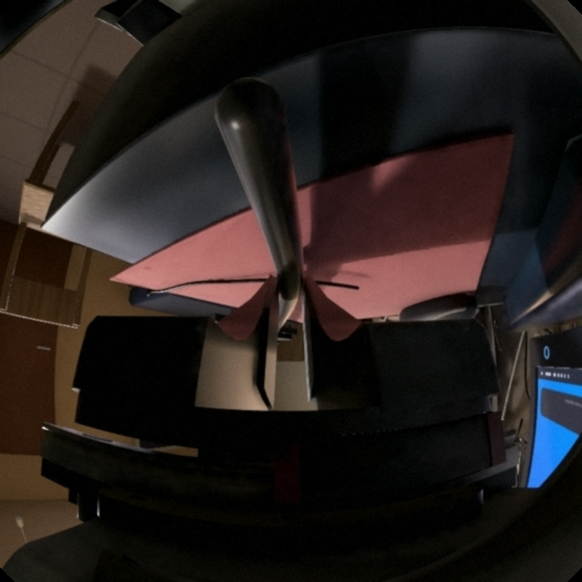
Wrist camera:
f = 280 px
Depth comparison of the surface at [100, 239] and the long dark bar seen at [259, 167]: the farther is the surface at [100, 239].
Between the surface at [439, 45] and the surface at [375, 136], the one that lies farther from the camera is the surface at [375, 136].
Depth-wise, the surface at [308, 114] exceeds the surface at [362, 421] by three centimetres.
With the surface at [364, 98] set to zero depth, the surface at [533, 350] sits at eighteen centimetres.
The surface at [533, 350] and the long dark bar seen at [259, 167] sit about thirty-six centimetres from each other.
